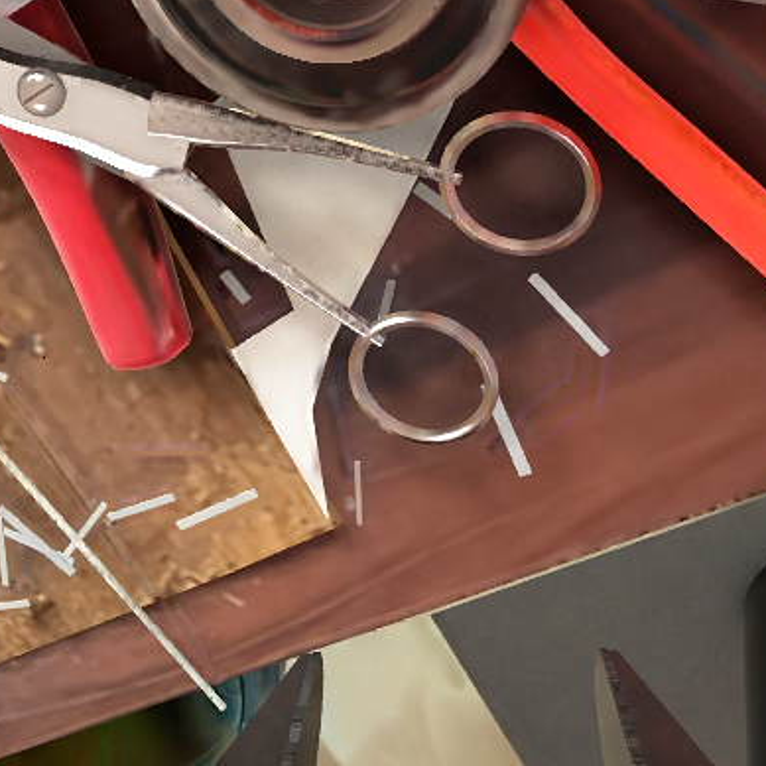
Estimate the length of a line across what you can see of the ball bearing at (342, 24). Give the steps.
Actual size ~ 5.6 cm
Edge pixels: (146, 24), (519, 24)
Apparent size = 519 - 146 = 373 px
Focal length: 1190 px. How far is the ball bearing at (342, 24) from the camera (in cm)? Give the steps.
Distance = focal length * actual size / apparent size = 1190 * 5.6 / 373 = 17.9 cm
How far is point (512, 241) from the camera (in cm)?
20.6
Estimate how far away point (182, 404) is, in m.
0.239
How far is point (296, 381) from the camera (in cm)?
23.0
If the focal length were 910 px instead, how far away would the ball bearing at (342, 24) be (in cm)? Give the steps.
Distance = focal length * actual size / apparent size = 910 * 5.6 / 373 = 13.7 cm
